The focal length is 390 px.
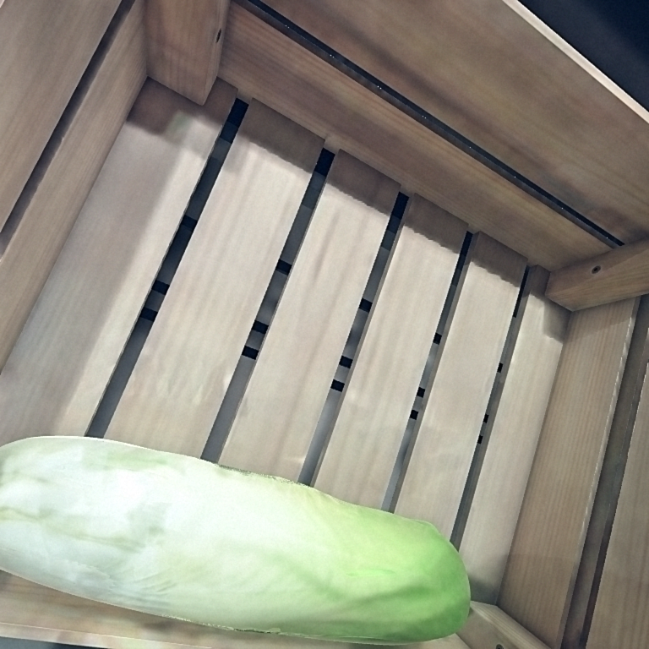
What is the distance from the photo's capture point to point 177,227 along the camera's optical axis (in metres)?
0.272

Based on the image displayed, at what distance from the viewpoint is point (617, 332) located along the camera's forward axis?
0.344 metres

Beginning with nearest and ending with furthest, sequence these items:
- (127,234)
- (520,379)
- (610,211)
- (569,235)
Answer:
(127,234) < (610,211) < (569,235) < (520,379)

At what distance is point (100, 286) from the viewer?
254 mm

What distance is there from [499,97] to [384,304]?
160 millimetres

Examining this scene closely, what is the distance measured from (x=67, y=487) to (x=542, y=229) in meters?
0.380

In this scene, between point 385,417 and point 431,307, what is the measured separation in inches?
4.05

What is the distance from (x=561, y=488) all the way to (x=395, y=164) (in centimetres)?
30.9

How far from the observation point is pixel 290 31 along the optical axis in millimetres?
242

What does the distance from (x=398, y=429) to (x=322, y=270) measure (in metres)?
0.145

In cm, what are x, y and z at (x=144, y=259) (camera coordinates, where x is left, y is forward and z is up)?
(12.1, 26.3, 4.4)

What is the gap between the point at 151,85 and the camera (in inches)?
10.56

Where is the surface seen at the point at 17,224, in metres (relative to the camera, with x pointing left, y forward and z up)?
(0.147, 0.187, 0.048)

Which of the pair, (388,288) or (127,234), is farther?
(388,288)

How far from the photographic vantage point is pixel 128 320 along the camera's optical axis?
0.258 m

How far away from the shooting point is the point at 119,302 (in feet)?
0.843

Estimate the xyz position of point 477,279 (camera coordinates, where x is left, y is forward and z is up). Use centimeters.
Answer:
(-14.0, 35.7, 4.1)

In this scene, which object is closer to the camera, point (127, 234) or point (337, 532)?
point (337, 532)

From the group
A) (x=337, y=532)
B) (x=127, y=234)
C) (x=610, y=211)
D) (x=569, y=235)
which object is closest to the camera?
(x=337, y=532)

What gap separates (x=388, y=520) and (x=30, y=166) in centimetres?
29.4

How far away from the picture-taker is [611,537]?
289mm

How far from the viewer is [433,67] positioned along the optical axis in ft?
0.770

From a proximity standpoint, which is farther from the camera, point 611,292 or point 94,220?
point 611,292
